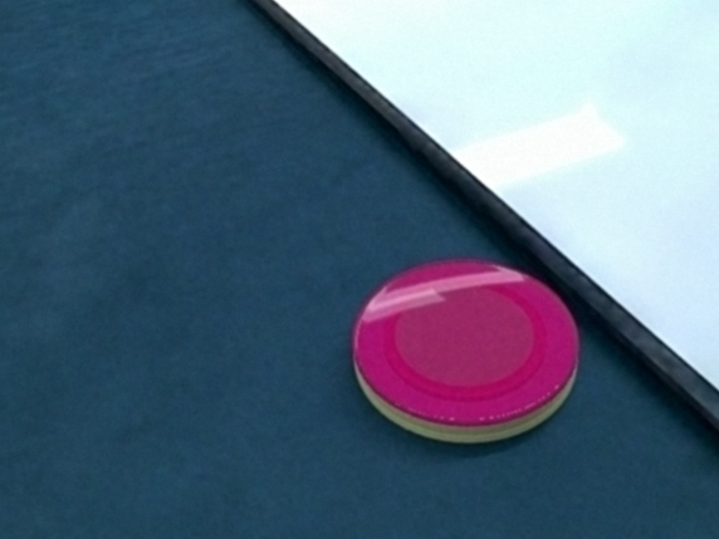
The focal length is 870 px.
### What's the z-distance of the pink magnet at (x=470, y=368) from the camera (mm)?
113 millimeters.

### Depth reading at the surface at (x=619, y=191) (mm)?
143 millimeters.

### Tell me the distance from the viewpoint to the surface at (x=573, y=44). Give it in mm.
181 millimeters.

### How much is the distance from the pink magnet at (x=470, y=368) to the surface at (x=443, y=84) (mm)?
78 millimeters.

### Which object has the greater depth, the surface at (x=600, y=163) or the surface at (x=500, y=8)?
The surface at (x=500, y=8).

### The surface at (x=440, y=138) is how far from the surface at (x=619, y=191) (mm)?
34 millimeters.

